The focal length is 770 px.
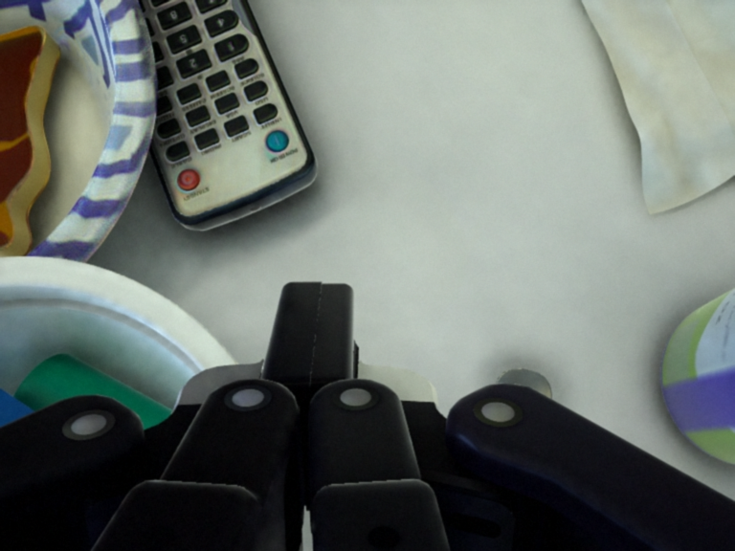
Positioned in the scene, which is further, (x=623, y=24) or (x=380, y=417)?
(x=623, y=24)

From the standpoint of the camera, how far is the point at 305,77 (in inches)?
10.86

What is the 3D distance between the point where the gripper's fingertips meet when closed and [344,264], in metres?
0.117

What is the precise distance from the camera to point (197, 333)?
0.196 metres

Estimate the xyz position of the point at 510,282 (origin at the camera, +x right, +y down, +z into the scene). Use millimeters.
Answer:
(47, 2, 252)

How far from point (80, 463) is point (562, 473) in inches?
2.07

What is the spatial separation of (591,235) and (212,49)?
141 millimetres

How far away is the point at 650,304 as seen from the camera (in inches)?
9.67

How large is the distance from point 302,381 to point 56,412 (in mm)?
31

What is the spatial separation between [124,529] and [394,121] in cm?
21.6

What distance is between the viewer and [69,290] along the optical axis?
20.3 cm

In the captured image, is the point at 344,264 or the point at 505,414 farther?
the point at 344,264

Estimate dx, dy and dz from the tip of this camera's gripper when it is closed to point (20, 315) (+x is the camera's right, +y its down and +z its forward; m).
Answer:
(-0.090, 0.002, 0.074)

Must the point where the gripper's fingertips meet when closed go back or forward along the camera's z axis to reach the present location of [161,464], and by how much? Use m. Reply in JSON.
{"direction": "back", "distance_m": 0.050}

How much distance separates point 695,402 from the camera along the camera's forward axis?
0.208m

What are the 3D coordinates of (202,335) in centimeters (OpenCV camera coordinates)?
(-4.2, 1.5, 19.6)

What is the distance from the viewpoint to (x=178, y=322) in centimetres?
19.7

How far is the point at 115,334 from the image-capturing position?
221mm

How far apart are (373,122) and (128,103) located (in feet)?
0.271

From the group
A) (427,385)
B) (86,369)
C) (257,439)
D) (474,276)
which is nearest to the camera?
(257,439)

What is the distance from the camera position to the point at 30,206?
0.871 ft

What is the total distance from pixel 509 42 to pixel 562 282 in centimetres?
8.8

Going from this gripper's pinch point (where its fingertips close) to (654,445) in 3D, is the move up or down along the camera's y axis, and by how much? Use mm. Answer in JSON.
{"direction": "down", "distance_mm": 43}

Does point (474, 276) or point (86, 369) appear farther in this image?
point (474, 276)

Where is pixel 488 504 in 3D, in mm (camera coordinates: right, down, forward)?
(14, 27, 90)

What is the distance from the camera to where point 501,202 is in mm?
258

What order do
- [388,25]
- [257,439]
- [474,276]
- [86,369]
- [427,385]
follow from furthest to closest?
[388,25], [474,276], [86,369], [427,385], [257,439]
